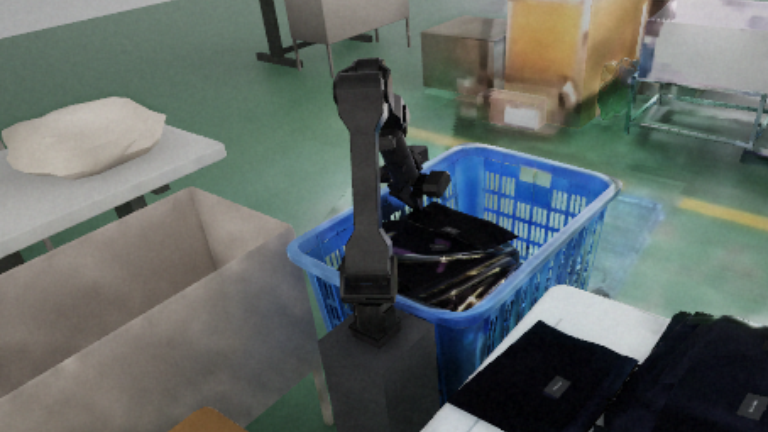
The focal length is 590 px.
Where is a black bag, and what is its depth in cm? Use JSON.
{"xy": [442, 216], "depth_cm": 132.7}
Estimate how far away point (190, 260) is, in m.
1.634
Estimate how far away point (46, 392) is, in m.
1.021
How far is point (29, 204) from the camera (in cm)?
139.5
